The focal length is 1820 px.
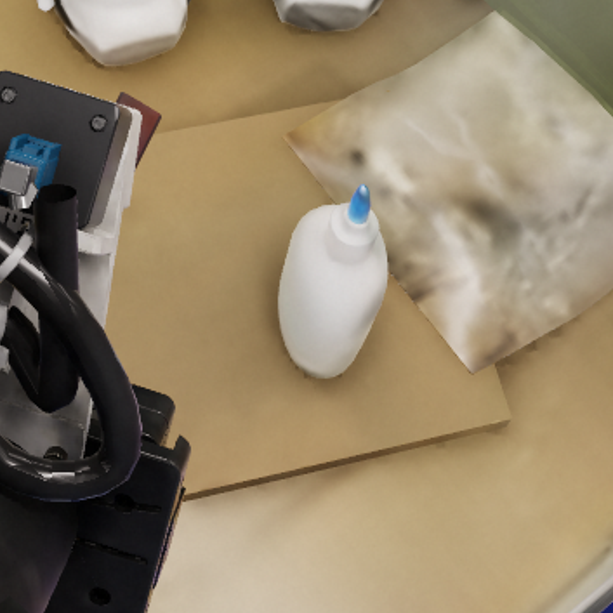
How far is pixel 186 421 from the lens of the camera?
61.0 centimetres

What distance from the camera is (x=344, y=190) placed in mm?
643

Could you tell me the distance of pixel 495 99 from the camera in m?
0.664

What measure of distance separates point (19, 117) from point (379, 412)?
241 mm

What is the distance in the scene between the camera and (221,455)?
0.607 metres

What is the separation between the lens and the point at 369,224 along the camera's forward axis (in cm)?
54.8

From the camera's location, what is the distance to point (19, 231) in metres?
0.407

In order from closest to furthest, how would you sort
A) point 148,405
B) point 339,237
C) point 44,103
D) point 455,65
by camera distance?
1. point 44,103
2. point 148,405
3. point 339,237
4. point 455,65

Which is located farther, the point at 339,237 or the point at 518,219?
the point at 518,219

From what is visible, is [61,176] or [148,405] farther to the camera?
[148,405]

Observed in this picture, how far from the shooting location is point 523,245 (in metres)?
0.639

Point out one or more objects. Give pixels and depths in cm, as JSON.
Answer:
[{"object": "white glue bottle", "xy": [325, 242], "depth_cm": 56.6}]

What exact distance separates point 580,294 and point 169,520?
9.65 inches

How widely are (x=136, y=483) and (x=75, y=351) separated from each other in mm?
55

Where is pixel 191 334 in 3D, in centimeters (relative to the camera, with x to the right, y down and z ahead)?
(-3.9, 1.0, 62.1)

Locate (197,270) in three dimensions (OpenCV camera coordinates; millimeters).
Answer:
(-38, -13, 630)

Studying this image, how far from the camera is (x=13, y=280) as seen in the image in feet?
1.300

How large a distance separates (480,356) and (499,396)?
1.5cm
